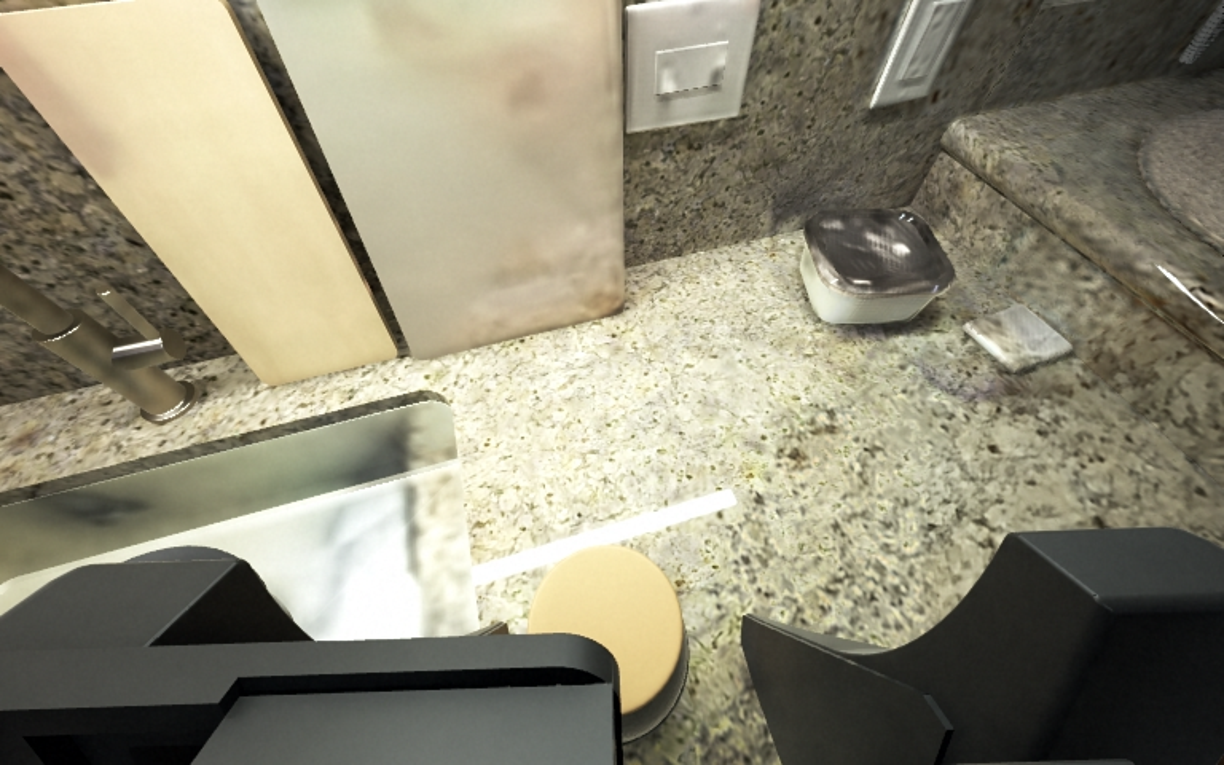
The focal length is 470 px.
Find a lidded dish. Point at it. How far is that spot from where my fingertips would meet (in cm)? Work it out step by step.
Where the fingertips would meet: pixel (625, 629), depth ≈ 14.9 cm
Lidded dish: pixel (867, 282), depth ≈ 47.0 cm
Ahead = object depth - fingertip depth = 47.0 - 14.9 = 32.1 cm
Right of the fingertips ≈ 25.0 cm
Down from the fingertips ≈ -17.7 cm
Distance = √(ahead² + right² + down²) = √(32.1² + 25.0² + (-17.7)²) = 44.4 cm
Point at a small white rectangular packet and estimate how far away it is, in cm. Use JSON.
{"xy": [1020, 338], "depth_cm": 49.9}
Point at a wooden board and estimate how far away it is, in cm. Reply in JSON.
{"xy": [238, 247], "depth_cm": 39.3}
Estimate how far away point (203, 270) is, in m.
0.397
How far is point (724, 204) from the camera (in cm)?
55.5
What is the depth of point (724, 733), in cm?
32.1
